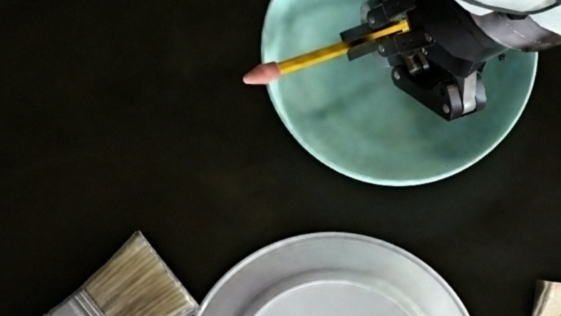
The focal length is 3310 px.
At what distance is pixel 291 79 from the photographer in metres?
2.079

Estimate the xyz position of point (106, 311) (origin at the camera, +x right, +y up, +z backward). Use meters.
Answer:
(-0.108, -0.095, -2.050)

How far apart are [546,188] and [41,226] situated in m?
0.318

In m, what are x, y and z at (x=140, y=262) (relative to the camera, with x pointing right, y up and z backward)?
(-0.087, -0.065, -2.059)

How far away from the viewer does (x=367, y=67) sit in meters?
2.097

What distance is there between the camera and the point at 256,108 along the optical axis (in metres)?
2.094

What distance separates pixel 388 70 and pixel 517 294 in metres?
0.164

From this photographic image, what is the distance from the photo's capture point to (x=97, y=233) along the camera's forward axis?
2.075 m

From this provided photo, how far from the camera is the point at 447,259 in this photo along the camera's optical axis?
2.070 meters

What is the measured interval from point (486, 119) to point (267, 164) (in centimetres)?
14.0

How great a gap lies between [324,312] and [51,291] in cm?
17.1

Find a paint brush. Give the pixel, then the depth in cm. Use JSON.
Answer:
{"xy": [111, 311], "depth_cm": 205.0}

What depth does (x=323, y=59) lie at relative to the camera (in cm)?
202.0

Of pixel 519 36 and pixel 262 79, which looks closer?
pixel 519 36

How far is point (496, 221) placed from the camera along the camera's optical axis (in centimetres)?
207.5

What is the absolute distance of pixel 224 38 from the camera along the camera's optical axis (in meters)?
2.105

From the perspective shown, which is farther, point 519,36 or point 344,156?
point 344,156
